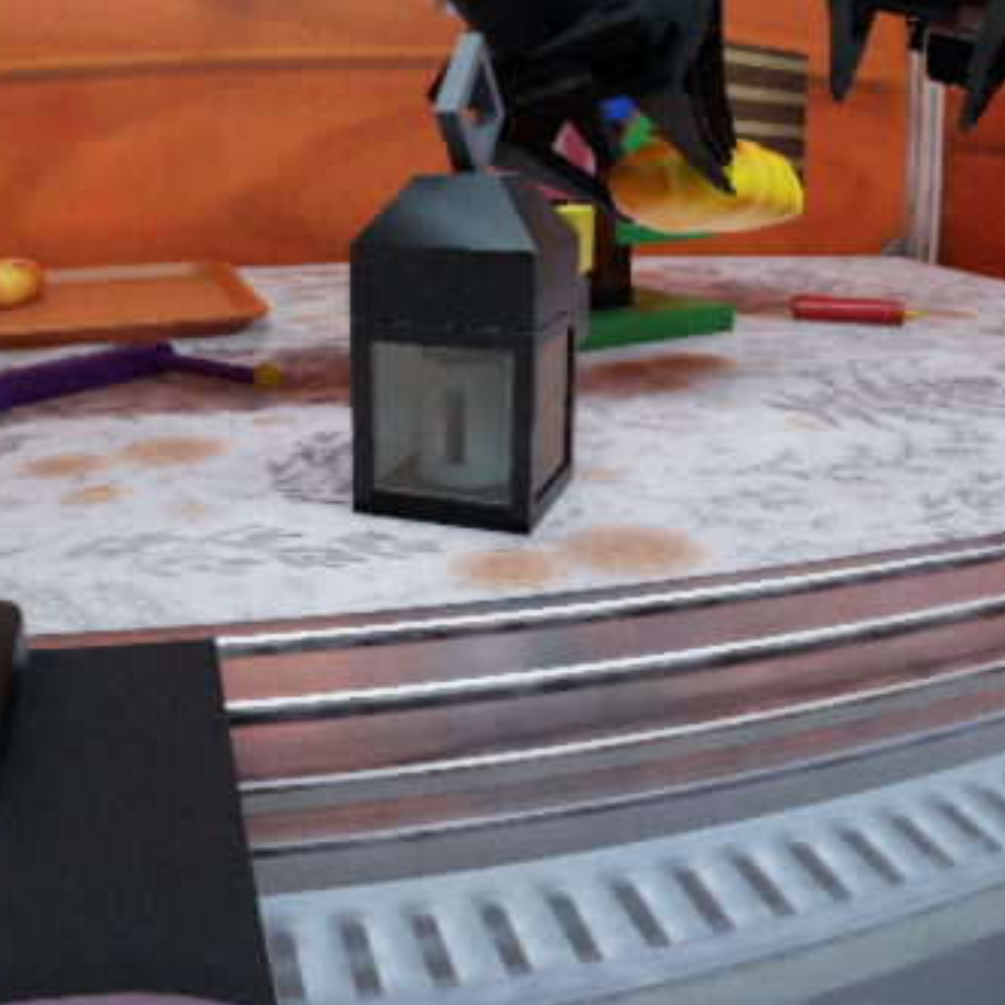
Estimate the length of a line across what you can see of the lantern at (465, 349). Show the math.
True size ≈ 14.5 cm
Edges: (455, 528), (483, 42)
Apparent size = √((483 − 455)² + (528 − 42)²) = 487 px
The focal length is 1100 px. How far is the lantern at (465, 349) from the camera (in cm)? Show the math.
Depth = focal length × true size ÷ apparent size = 1100 × 14.5 ÷ 487 = 32.8 cm
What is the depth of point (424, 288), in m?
0.312
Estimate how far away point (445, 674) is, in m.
0.230
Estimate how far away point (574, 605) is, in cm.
26.3
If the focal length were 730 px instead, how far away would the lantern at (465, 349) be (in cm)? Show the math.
Depth = focal length × true size ÷ apparent size = 730 × 14.5 ÷ 487 = 21.7 cm
